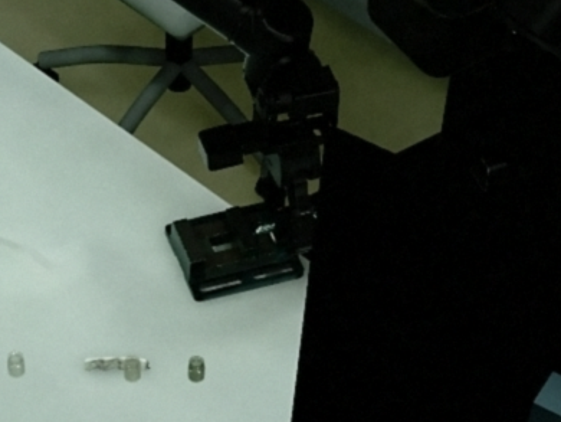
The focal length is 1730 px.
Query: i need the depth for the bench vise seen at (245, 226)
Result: 2.27m
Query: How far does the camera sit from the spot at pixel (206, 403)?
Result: 2.13m
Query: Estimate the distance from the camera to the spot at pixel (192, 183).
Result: 2.39m
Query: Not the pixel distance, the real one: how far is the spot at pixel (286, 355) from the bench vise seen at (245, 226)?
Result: 0.19m
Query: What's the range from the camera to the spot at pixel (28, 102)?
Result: 2.48m
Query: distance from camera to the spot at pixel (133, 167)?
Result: 2.40m
